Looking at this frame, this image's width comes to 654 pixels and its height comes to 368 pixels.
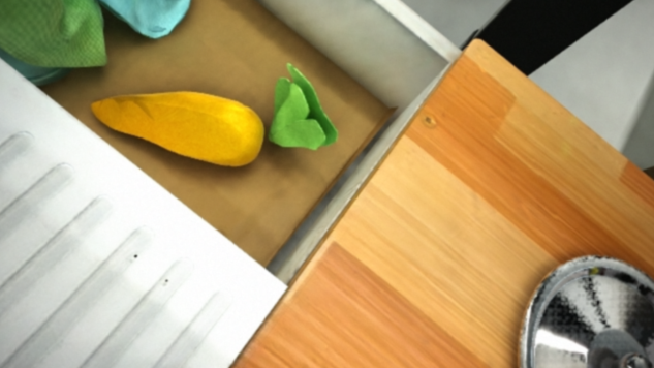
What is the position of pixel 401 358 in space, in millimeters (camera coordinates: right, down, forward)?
(29, 67, 144)

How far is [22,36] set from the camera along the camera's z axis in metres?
0.174

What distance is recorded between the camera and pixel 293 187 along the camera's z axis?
0.805 ft

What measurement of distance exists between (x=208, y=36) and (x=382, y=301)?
0.675 feet

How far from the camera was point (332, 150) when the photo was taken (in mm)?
253

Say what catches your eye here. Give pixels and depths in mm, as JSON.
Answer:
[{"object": "yellow carrot toy", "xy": [174, 119], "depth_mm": 214}]

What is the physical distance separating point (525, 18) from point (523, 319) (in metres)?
0.363

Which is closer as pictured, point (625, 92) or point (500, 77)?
point (500, 77)

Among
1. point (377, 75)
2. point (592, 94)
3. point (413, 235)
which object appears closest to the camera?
point (413, 235)

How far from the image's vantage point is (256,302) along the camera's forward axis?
13.7cm

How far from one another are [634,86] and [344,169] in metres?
1.224

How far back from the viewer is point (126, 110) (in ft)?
0.721

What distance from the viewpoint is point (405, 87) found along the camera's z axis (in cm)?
24.0

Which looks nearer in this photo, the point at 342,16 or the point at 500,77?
the point at 500,77

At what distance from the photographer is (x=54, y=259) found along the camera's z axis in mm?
127

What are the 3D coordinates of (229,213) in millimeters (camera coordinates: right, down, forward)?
(-63, 19, 241)

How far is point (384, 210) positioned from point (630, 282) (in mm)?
126

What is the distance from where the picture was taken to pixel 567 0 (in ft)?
1.190
